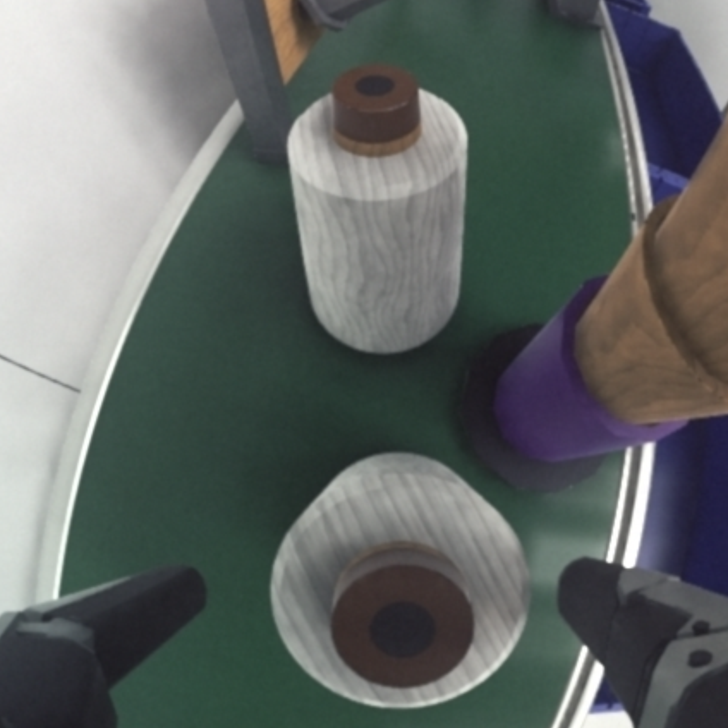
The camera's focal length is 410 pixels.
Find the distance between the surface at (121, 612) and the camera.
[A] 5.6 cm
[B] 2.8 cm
A
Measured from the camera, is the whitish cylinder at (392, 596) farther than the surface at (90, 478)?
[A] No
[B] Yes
A
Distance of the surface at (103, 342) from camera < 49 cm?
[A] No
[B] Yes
B
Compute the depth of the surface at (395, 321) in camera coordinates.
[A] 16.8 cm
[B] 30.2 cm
A
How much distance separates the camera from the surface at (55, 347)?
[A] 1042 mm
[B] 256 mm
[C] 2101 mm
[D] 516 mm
B
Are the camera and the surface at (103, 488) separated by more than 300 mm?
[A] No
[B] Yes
A
